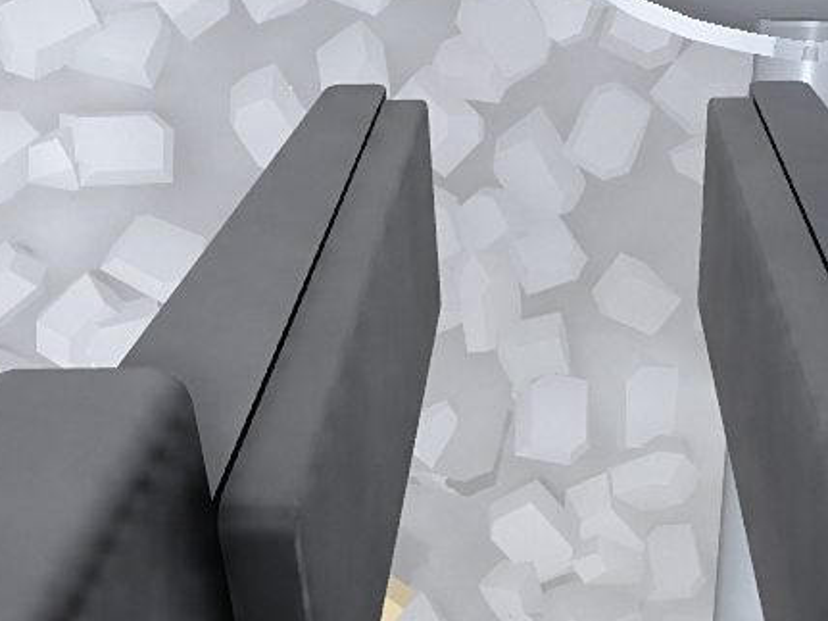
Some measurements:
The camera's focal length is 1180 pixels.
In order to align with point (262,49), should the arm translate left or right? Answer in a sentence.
From the hand's current position, point (262,49) is to the left.
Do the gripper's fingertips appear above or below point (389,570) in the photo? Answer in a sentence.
In the photo, the gripper's fingertips are above point (389,570).
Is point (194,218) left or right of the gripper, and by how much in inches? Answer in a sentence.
The TCP must translate sideways to align with point (194,218), by 2.0 inches left.
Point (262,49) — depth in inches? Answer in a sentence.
Seen from the camera, point (262,49) lies at a depth of 6.3 inches.
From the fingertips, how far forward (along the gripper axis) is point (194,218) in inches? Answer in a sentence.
Along the gripper's pointing direction, point (194,218) lies ahead of the fingertips by 2.6 inches.
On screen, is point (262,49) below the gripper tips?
No.
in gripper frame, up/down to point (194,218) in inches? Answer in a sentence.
On the wrist cam picture, point (194,218) is away from where the fingers aim, vertically, by 1.2 inches down.
